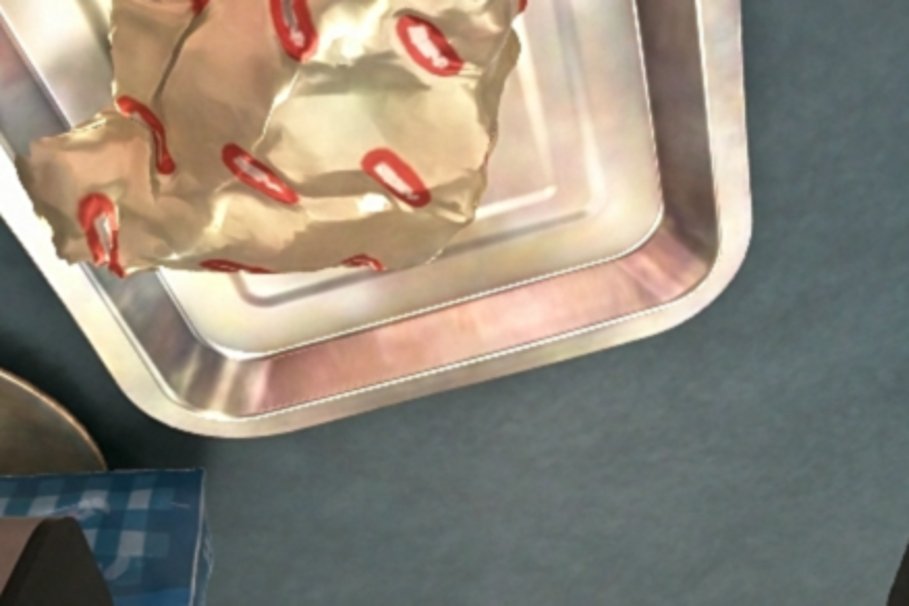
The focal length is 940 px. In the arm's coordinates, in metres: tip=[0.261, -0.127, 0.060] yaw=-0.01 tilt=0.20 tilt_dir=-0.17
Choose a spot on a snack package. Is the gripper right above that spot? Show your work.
Snack package: pixel (233, 84)
Spot straight below the gripper: (413, 63)
Offset right in the picture ≈ -0.035 m
Offset up in the picture ≈ -0.001 m
Picture right, in the arm's axes = (cos(yaw), sin(yaw)) = (cos(-0.01), sin(-0.01)) = (1.000, -0.010)
Picture up, in the arm's axes = (-sin(yaw), cos(yaw)) = (0.010, 1.000)
Move = offset right · picture right + offset up · picture up = -0.035 · (1.000, -0.010) + (-0.001) · (0.010, 1.000) = (-0.035, -0.001) m
Target = tip + move = (0.261, -0.127) + (-0.035, -0.001) = (0.226, -0.128) m
Distance to move = √((-0.035)² + (-0.001)²) = 0.035 m
Lined up (within 0.02 m)? 0.035 ≥ 0.02, so no
